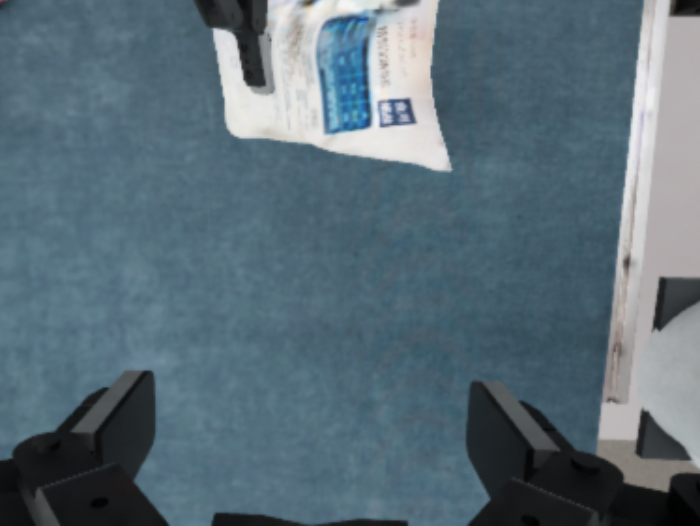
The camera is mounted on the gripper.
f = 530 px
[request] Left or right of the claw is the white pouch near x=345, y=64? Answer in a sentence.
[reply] Compared with the jaws, the white pouch near x=345, y=64 is off to the right.
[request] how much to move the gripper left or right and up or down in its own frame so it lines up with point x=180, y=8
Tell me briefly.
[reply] Go 11.2 centimeters to the left and 19.5 centimeters up.
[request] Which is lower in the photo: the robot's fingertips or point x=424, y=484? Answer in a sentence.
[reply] In the photo, point x=424, y=484 appears lower than the robot's fingertips.
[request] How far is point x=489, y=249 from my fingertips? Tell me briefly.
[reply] The distance separating point x=489, y=249 from the fingertips is 37.3 centimeters.
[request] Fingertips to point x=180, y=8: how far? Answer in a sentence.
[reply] Measured at the fingertips, my distance to point x=180, y=8 is 40.5 centimeters.
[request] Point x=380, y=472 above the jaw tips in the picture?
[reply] No.
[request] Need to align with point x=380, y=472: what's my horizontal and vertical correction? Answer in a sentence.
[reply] The end effector points straight at point x=380, y=472 after shifting 7.0 centimeters to the right and 23.1 centimeters down.
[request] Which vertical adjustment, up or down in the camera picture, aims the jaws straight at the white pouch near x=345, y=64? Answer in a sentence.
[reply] In the gripper's camera frame, the direction toward the white pouch near x=345, y=64 is up.
